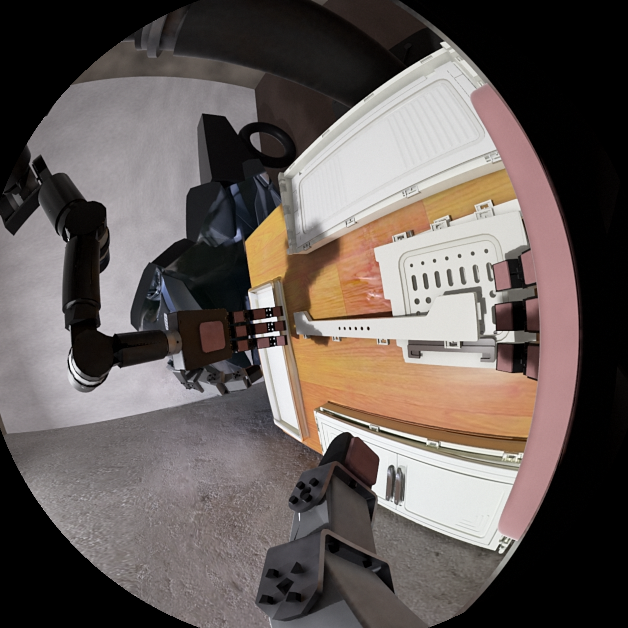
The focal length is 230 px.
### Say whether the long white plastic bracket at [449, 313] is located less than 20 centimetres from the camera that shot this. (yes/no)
No.

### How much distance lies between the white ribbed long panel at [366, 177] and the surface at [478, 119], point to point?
Roughly 19.9 centimetres.

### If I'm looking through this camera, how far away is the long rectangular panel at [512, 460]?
I'd say 17.5 centimetres.

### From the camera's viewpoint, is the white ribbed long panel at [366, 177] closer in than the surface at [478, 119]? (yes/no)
No.

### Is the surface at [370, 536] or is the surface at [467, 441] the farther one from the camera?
The surface at [467, 441] is further away.

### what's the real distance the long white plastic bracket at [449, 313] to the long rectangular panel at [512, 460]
I'd say 22.5 centimetres.

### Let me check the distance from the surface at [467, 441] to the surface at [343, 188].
Straight line: 45.2 centimetres.

